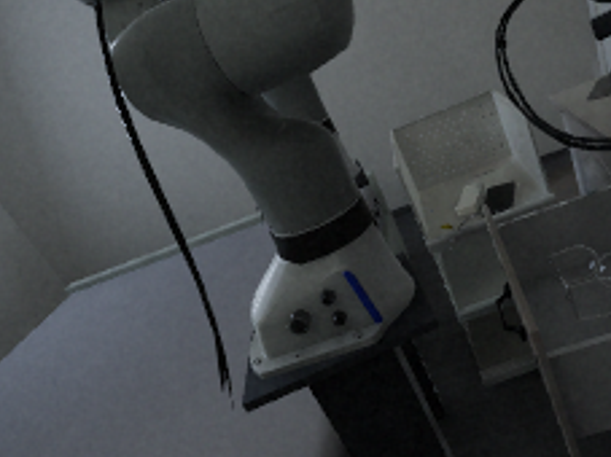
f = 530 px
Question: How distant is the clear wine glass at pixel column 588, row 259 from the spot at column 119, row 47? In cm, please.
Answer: 69.6 centimeters

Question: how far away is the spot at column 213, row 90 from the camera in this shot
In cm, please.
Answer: 54.6 centimeters

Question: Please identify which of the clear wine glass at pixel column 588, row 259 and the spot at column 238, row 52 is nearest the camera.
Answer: The spot at column 238, row 52

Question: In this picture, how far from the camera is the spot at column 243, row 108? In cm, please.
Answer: 57.0 centimeters

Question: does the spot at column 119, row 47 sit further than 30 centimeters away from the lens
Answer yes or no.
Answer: Yes

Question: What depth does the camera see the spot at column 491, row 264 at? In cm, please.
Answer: 150.2 centimeters

